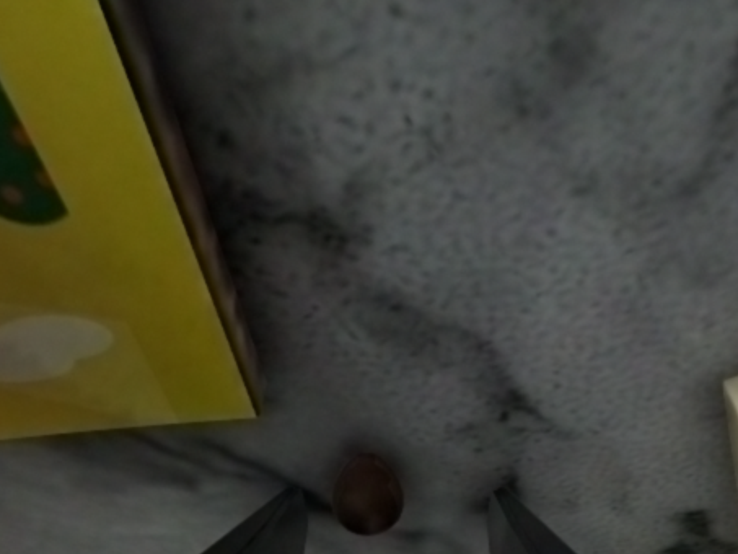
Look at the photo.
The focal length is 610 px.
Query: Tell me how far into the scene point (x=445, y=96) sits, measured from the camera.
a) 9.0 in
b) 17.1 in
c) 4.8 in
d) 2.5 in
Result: d
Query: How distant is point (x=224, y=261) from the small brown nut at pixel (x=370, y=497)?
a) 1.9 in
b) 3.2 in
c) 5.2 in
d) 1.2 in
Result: a
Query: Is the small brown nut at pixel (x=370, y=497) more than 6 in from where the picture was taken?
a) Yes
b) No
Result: b
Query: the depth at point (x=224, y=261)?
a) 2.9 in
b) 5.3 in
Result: a
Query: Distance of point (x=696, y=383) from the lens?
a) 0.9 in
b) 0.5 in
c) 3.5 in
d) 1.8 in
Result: c
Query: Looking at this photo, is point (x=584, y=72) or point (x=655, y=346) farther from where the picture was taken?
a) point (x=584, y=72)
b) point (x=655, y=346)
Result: b
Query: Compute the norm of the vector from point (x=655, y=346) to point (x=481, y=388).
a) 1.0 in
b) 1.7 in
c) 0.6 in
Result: a
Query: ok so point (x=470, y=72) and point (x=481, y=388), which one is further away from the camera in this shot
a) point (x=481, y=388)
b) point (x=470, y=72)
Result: a
